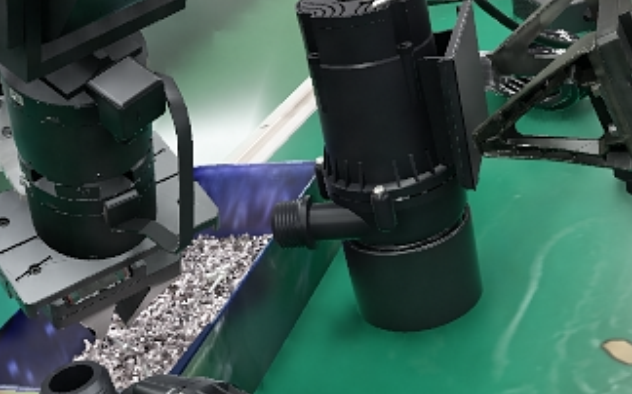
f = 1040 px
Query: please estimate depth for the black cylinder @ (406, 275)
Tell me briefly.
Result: Approximately 55.0 centimeters.
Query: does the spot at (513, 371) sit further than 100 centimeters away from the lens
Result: no
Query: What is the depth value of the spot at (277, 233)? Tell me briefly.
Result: Maybe 55.5 centimeters.
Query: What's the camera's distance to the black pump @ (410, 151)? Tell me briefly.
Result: About 52.2 centimeters.
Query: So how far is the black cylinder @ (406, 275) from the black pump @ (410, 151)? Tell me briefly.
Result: Straight line: 7.1 centimeters.
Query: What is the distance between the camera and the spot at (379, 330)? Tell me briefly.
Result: Looks like 57.7 centimeters.
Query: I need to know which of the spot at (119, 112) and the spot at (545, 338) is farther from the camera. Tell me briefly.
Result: My answer is the spot at (545, 338).
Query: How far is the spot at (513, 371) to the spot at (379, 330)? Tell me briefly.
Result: Looks like 8.9 centimeters.
